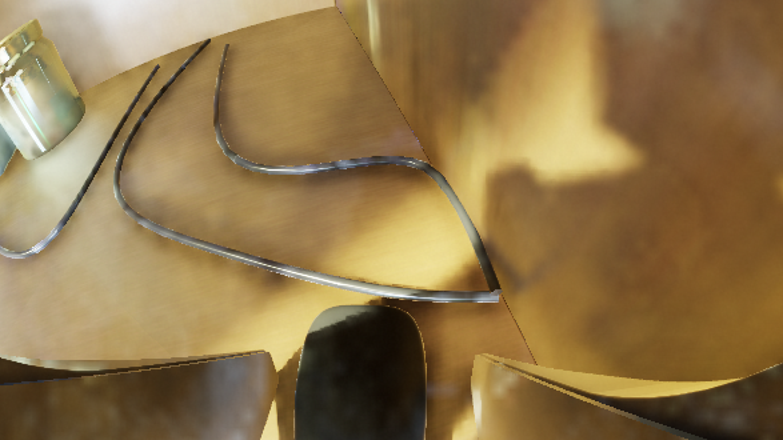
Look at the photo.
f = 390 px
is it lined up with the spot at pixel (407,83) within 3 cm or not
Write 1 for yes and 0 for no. 0
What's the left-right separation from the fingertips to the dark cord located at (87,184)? 15.3 cm left
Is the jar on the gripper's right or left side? left
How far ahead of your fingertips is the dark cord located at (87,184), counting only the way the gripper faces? 7.7 cm
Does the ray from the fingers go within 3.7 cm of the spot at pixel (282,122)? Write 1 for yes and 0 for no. 0
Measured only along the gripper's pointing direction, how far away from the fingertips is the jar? 10.5 cm
